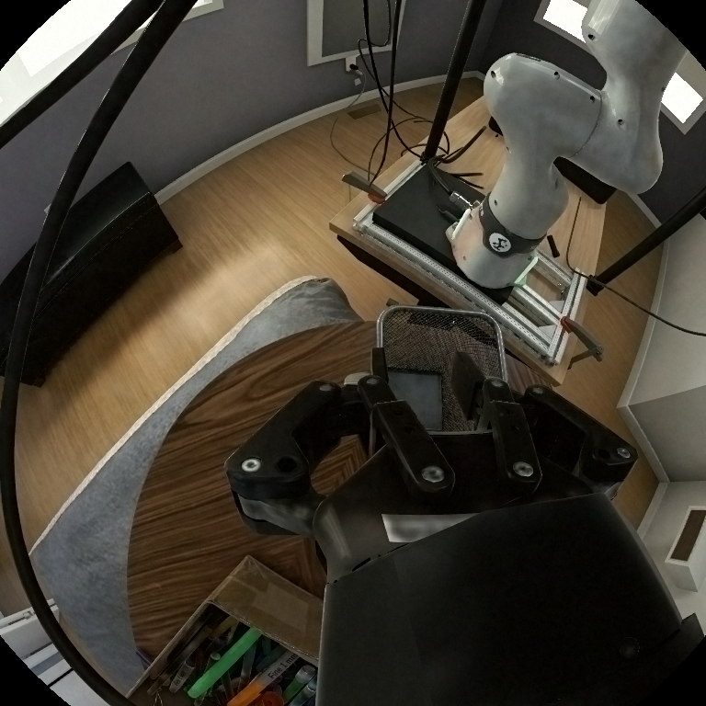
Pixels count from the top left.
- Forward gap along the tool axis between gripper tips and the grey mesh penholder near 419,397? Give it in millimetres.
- 115 mm
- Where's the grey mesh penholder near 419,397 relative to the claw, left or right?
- right
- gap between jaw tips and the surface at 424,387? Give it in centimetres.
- 15.2 cm
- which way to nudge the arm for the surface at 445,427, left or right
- right
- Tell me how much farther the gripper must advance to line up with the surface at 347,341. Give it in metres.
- 0.150 m
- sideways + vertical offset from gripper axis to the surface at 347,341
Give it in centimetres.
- left by 4.8 cm and down by 4.4 cm
